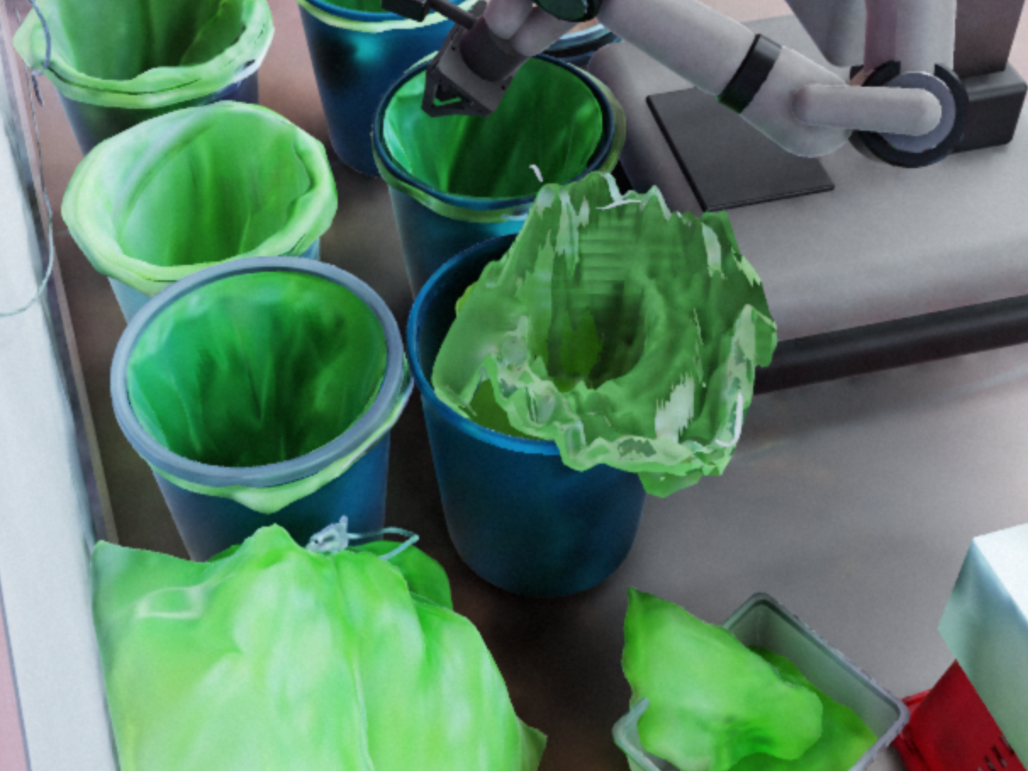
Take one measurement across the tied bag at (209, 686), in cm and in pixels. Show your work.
True span ≈ 18.7 cm
Edge pixels: (107, 697), (361, 672)
Span in pixels = √((361 - 107)² + (697 - 672)²) = 255 px
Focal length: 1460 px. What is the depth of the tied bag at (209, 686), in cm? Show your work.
Depth = focal length · true span / span in pixels = 1460 · 18.7 / 255 = 107.1 cm
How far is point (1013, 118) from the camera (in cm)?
159.5
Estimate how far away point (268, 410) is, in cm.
148.2
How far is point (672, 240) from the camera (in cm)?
131.1
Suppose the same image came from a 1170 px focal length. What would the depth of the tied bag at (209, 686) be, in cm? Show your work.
Depth = focal length · true span / span in pixels = 1170 · 18.7 / 255 = 85.8 cm
